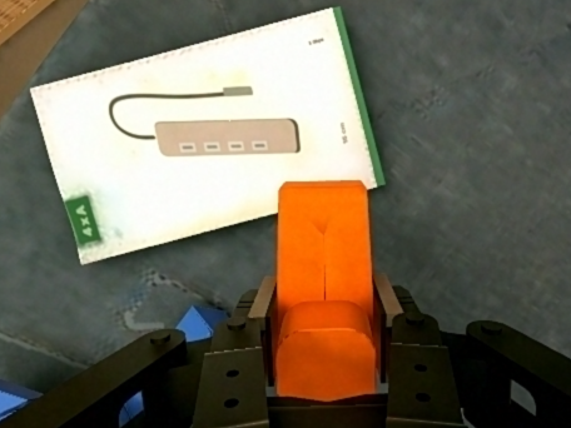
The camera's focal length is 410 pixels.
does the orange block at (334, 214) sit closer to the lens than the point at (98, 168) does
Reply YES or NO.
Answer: YES.
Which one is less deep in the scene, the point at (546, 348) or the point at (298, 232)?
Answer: the point at (546, 348)
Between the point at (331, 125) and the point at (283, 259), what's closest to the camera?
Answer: The point at (283, 259), it seems.
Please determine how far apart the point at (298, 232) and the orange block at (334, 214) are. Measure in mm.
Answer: They're about 14 mm apart.
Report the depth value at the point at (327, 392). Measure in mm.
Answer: That's 116 mm.
